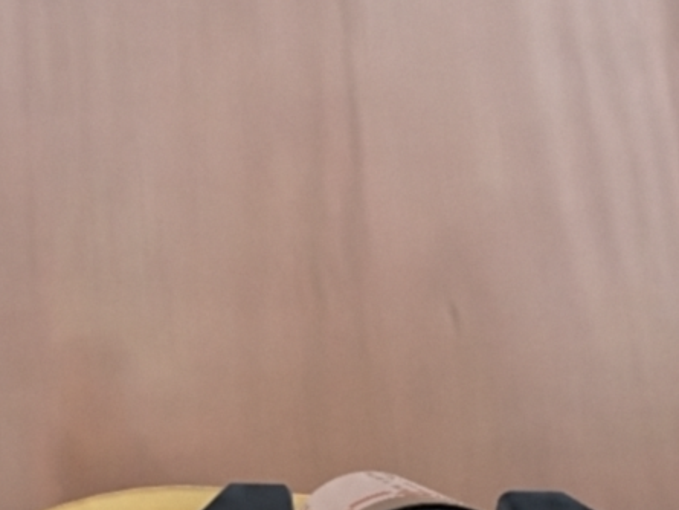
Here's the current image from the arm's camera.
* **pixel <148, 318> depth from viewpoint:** 9.6 inches.
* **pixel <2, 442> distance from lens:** 9.5 inches.
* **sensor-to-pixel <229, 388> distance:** 9.6 inches.
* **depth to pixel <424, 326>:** 9.7 inches.
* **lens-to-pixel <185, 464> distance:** 9.6 inches.
